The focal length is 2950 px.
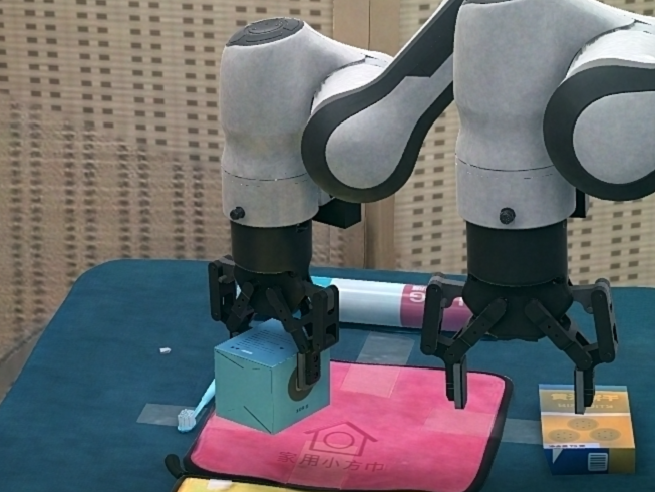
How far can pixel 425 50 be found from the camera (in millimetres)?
2526

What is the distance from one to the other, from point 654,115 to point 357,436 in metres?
0.919

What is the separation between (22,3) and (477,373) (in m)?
0.710

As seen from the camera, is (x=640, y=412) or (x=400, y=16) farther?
(x=400, y=16)

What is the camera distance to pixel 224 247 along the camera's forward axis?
3.383 m

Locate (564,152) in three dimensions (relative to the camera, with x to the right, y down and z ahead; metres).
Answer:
(0.164, -0.065, 2.052)

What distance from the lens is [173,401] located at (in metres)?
2.972

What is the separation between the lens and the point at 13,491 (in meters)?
2.790

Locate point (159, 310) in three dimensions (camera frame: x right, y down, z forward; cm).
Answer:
(-18.1, 7.0, 318.7)

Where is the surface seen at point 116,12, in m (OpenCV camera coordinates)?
(-0.236, -0.261, 3.300)

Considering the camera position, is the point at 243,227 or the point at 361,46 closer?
the point at 243,227

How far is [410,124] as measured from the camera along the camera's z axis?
2.541 m

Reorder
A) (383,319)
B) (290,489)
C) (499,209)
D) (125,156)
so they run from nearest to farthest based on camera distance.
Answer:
(499,209)
(290,489)
(383,319)
(125,156)

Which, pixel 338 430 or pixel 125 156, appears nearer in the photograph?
pixel 338 430

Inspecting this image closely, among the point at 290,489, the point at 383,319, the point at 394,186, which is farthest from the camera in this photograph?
the point at 383,319

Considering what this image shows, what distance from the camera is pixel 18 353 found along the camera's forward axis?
11.507 ft

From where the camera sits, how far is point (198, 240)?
133.37 inches

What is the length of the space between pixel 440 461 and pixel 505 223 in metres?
0.710

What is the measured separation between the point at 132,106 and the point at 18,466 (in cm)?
62.8

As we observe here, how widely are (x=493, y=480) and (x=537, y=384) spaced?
0.223m

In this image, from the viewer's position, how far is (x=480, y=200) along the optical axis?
7.106 feet

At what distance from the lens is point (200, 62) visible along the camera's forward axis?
3.303m

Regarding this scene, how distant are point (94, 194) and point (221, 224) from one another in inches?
6.00
